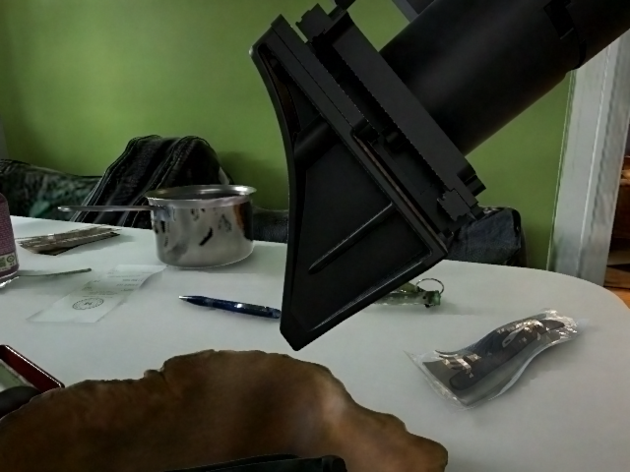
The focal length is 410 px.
Less than 70 centimetres from the camera: is that where the blue pen at pixel [260, 312] is? (Y/N)
Y
What is the distance between the camera and the spot at [480, 228], in cm? Tell me briefly.
95.7 centimetres, roughly.
i need the depth for the plastic packet at pixel [471, 372]
Give it in cm. Tell me briefly.
Somewhere near 31.8 centimetres.
what is distance of the silver metal pot at pixel [187, 222] to the camera
Give it in cm. Tell me briefly.
57.9 centimetres from the camera.
From the camera's point of view, is the spot at [112, 110] more than 70 centimetres away? (Y/N)
Y
Report the depth value at the receipt at pixel [94, 300]. Give it in cm. Tell me briefly.
Depth: 49.1 centimetres.
Compute the depth difference, the spot at [478, 222] minus the spot at [364, 53]. Give it in cm. Answer in a sentence.
Depth difference is 82.6 centimetres.
Can you see whether the spot at [363, 253] or the spot at [78, 163] is farther from the camera? Answer in a sentence.
The spot at [78, 163] sits farther back.
